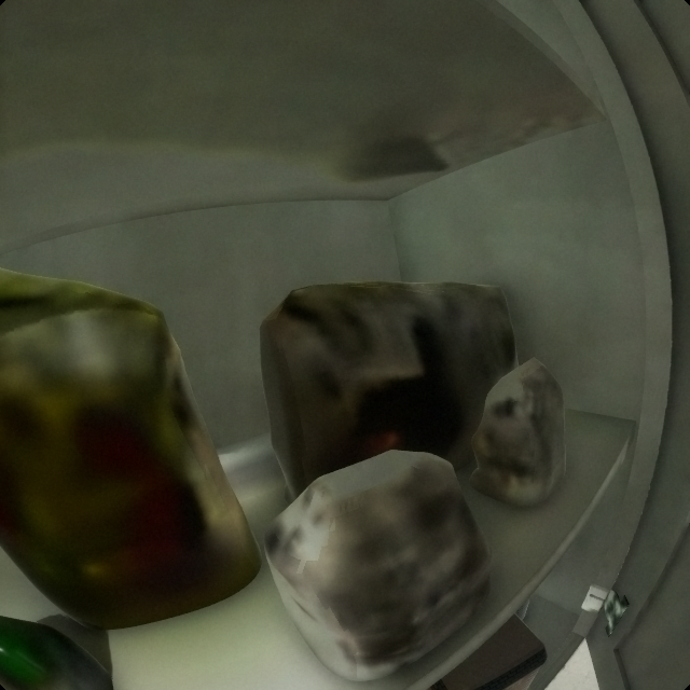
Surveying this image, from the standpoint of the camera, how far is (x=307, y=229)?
1.055 ft

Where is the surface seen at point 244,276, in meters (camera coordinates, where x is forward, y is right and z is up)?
(0.293, -0.093, 0.063)

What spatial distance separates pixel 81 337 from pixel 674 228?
0.300 meters

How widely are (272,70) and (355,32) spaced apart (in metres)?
0.038

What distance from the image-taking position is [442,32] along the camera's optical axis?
0.086 m

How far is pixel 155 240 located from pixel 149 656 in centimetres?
29.0

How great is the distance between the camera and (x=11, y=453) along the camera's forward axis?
7.4cm

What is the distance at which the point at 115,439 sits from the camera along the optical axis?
96 mm

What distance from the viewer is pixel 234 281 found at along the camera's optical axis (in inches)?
11.36

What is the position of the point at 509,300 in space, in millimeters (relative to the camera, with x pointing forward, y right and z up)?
(266, 144, 39)

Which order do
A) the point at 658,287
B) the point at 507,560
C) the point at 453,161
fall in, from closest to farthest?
the point at 507,560 < the point at 658,287 < the point at 453,161

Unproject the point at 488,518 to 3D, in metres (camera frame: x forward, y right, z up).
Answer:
(0.143, 0.073, -0.088)

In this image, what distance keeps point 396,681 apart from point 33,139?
10.00 inches

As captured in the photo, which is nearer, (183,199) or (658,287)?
(658,287)

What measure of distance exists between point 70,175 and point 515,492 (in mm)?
296

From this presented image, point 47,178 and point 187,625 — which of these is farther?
point 47,178

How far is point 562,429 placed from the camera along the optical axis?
0.496 ft

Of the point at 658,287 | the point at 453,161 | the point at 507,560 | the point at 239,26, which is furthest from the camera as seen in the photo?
the point at 453,161

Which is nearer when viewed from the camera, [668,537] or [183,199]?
[668,537]

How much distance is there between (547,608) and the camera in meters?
0.248

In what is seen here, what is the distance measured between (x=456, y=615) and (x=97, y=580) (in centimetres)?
14.0

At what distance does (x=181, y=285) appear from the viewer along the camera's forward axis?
0.264 m

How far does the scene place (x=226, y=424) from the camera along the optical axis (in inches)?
11.48
